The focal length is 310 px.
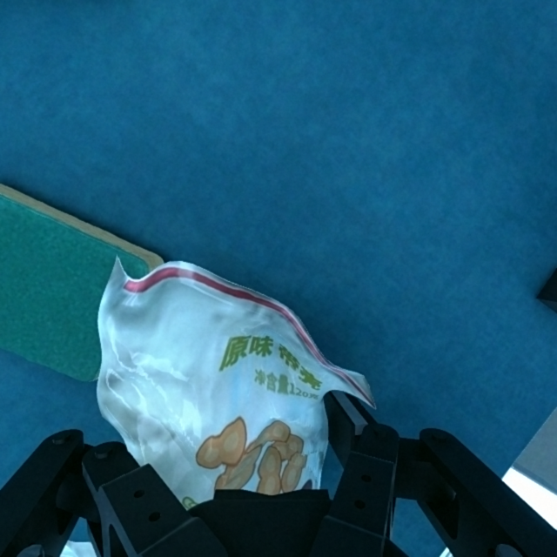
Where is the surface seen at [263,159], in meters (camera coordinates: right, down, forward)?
(-0.009, -0.068, 0.180)

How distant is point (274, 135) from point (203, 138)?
0.040 m

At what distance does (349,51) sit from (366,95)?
0.025 meters

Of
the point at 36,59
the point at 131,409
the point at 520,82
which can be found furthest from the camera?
the point at 520,82

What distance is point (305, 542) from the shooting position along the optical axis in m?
0.070

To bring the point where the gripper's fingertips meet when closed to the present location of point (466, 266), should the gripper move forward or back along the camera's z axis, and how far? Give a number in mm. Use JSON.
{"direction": "forward", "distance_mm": 46}

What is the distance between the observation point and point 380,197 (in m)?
0.189

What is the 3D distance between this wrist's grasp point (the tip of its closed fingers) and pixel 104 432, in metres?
0.115

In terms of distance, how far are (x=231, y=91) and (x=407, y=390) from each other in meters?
0.211

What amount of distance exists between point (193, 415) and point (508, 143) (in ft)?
0.752

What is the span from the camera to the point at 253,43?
0.173 meters

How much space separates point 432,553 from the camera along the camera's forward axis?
22.1 cm

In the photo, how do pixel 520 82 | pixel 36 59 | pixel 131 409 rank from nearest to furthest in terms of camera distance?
pixel 131 409
pixel 36 59
pixel 520 82

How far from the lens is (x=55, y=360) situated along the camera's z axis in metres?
0.151

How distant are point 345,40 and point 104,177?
6.10 inches

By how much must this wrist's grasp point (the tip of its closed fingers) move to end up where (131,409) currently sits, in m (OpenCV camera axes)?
(-0.043, -0.021, -0.057)

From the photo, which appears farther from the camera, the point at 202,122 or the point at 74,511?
the point at 202,122

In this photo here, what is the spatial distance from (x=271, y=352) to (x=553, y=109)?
0.750 feet

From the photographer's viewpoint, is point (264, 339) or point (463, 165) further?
point (463, 165)

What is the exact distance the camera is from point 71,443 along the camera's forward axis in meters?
0.104

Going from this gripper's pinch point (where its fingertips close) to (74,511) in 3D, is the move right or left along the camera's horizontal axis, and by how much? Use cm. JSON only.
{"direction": "left", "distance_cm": 6.2}

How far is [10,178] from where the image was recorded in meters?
0.170

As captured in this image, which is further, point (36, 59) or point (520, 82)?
point (520, 82)

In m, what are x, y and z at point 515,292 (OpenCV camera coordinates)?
(0.154, 0.009, 0.204)

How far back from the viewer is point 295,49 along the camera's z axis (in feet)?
0.575

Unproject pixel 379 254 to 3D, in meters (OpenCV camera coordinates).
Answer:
(0.062, -0.015, 0.193)

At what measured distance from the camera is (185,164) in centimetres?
17.7
